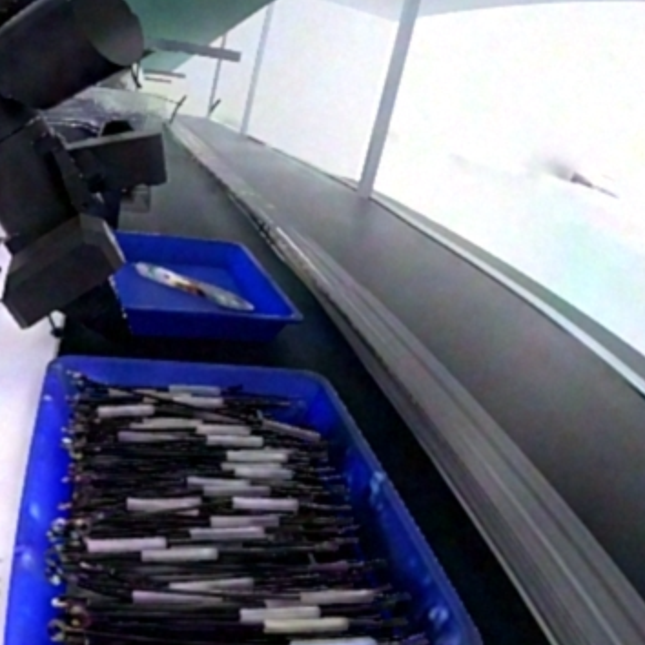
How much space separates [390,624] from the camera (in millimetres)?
190

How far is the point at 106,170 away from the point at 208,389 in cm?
14.3

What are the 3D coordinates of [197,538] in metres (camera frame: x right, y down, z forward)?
(-0.051, 0.088, 0.204)

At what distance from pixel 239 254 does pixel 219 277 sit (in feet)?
0.135

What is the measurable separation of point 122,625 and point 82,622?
0.054ft

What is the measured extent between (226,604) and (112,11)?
27.5 centimetres

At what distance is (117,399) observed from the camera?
284mm

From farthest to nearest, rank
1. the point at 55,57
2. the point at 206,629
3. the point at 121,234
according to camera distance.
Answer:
the point at 121,234
the point at 55,57
the point at 206,629

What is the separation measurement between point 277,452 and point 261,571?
8.1cm

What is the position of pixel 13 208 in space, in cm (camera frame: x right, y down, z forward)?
(-17.1, -6.9, 26.4)

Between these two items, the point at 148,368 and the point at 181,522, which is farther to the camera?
the point at 148,368

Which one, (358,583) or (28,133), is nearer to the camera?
(358,583)

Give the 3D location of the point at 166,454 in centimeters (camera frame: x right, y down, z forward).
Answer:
(-7.6, 6.4, 24.8)

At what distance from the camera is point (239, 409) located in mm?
306

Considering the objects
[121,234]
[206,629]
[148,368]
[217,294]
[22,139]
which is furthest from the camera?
[121,234]

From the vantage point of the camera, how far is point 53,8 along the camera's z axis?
0.646 ft

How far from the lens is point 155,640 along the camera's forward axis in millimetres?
156

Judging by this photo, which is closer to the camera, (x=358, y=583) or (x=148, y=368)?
(x=358, y=583)

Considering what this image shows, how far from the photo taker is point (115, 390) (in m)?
0.292

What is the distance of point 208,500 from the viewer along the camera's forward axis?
0.775ft

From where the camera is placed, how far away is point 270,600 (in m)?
0.186

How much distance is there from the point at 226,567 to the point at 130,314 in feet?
0.814

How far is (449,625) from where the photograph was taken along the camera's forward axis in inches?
7.53
